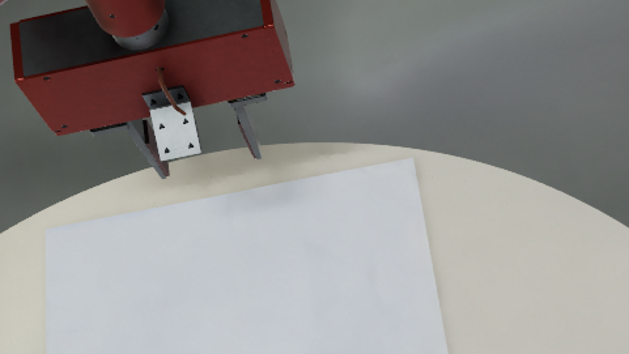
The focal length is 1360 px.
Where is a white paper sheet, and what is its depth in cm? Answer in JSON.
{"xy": [288, 293], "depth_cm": 99.5}
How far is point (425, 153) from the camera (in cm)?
104.0
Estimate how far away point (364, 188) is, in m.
1.030
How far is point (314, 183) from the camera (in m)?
1.039
